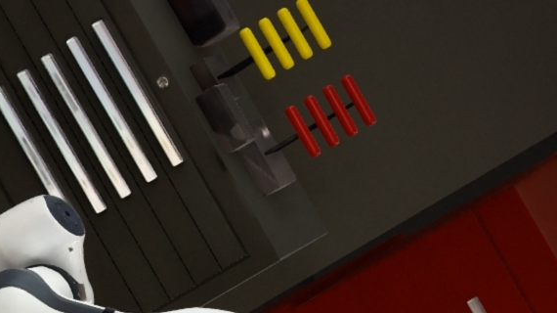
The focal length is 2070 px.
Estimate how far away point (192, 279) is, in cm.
338.4
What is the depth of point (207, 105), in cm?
335.9
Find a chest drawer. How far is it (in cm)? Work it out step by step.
Pixel: (109, 163)
Edges: (84, 150), (109, 135)
Apparent size = √((109 - 84)² + (150 - 135)²) = 29 px
Actual size ≈ 5.0 cm
Distance from the camera = focal length × actual size / apparent size = 2070 × 5.0 / 29 = 356.9 cm
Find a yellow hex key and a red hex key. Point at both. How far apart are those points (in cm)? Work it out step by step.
Yellow hex key: pixel (269, 74), depth ≈ 339.4 cm
Red hex key: pixel (334, 139), depth ≈ 340.3 cm
Offset across the image ≈ 15.0 cm
Depth offset = 340.3 - 339.4 = 0.9 cm
Straight-line distance = √(offset across the image² + depth offset²) = √(15.0² + 0.9²) = 15.0 cm
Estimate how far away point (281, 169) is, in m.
3.460
